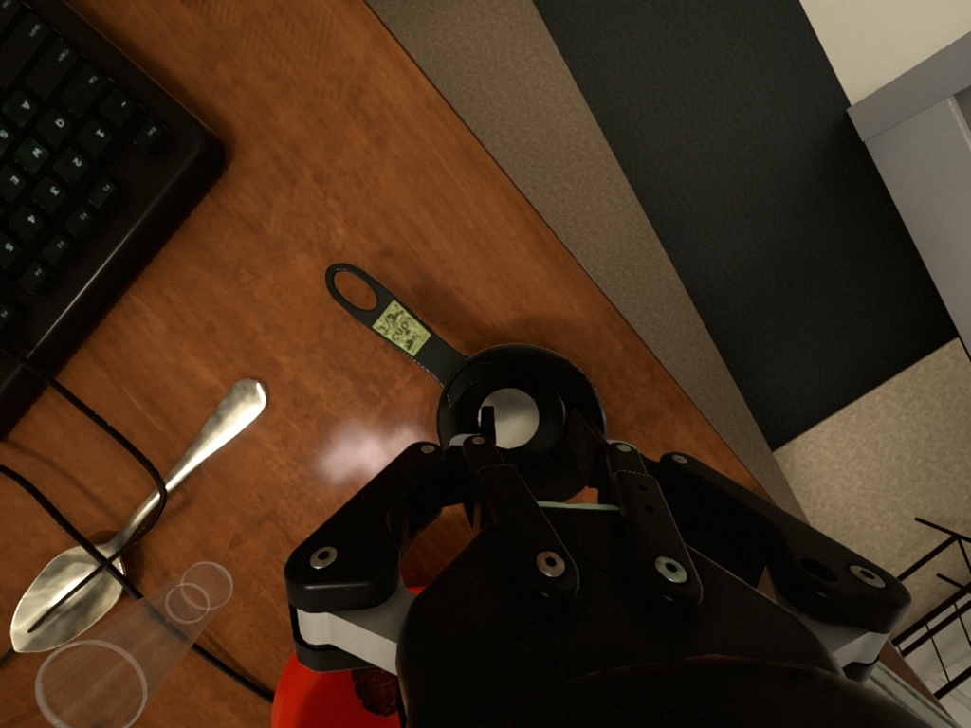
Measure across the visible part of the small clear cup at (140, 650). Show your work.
Physical size ~ 4.1 cm
Edge pixels: (117, 613), (162, 685)
Apparent size = sqrt((162 - 117)**2 + (685 - 613)**2) = 85 px
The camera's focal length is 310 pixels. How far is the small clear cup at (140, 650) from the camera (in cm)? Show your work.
Depth = focal length * physical size / apparent size = 310 * 4.1 / 85 = 15.0 cm
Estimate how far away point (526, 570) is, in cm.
6.2
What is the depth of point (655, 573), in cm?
6.3
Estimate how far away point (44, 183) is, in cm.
15.8
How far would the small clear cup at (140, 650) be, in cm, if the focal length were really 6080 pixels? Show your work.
Depth = focal length * physical size / apparent size = 6080 * 4.1 / 85 = 293.3 cm
